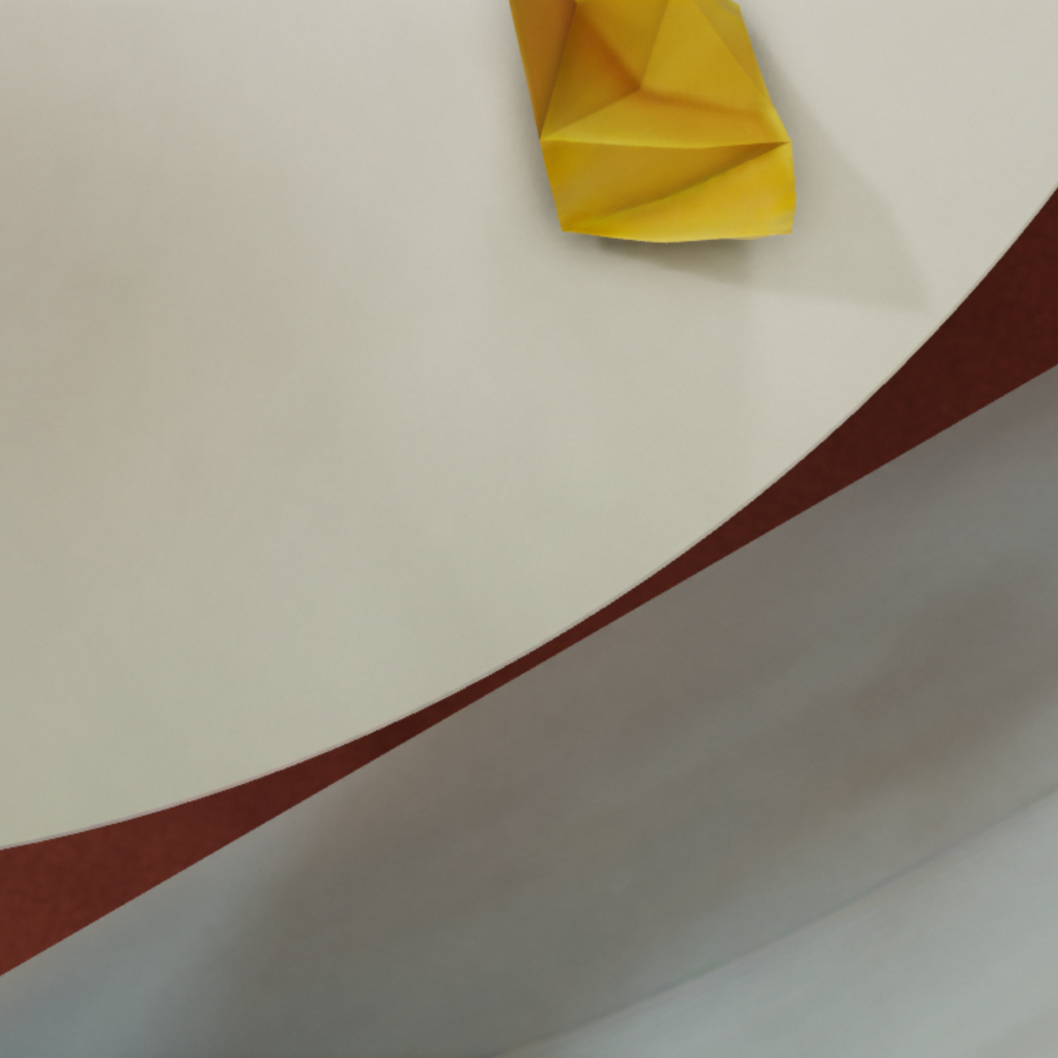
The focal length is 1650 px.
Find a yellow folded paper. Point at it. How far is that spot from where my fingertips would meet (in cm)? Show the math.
Where the fingertips would meet: pixel (539, 441), depth ≈ 11.5 cm
Yellow folded paper: pixel (645, 110), depth ≈ 36.0 cm
Ahead = object depth − fingertip depth = 36.0 − 11.5 = 24.5 cm
Right of the fingertips ≈ 3.4 cm
Down from the fingertips ≈ -8.5 cm
Straight-line distance = √(ahead² + right² + down²) = √(24.5² + 3.4² + (-8.5)²) = 26.2 cm
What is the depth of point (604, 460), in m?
0.388
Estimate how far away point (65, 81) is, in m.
0.374
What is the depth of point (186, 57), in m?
0.374
